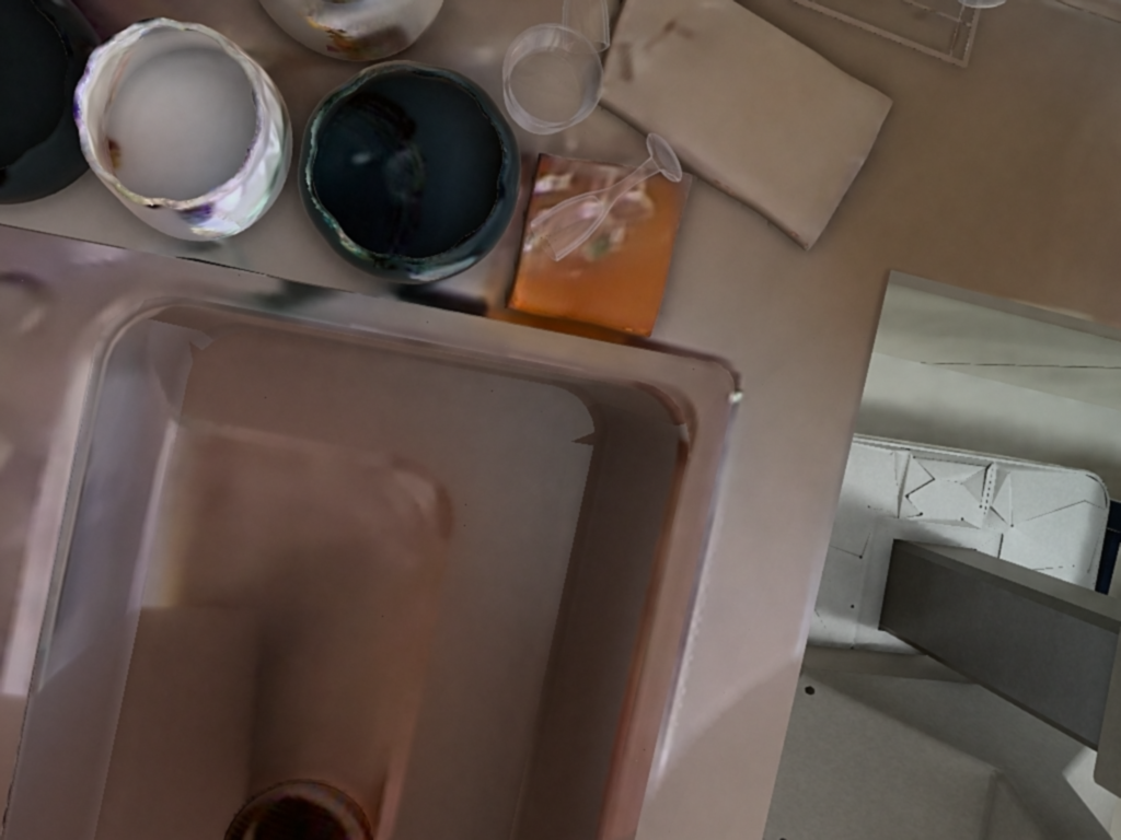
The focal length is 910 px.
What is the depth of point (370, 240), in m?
0.497
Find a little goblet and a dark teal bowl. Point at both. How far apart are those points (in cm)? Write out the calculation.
Little goblet: at (562, 235), depth ≈ 48.7 cm
Dark teal bowl: at (418, 148), depth ≈ 49.8 cm
Gap across the image ≈ 9.3 cm
Depth gap = 49.8 − 48.7 = 1.1 cm
Total distance = √(gap across the image² + depth gap²) = √(9.3² + 1.1²) = 9.4 cm
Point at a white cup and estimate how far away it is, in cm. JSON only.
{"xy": [193, 158], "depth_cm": 47.6}
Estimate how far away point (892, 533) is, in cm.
118.1
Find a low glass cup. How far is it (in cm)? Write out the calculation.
Pixel: (539, 73)
Edges: (552, 23), (552, 133)
Apparent size = 133 − 23 = 110 px
Physical size ≈ 5.5 cm
Depth = focal length × physical size / apparent size = 910 × 5.5 / 110 = 45.5 cm
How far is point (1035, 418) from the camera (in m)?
1.492
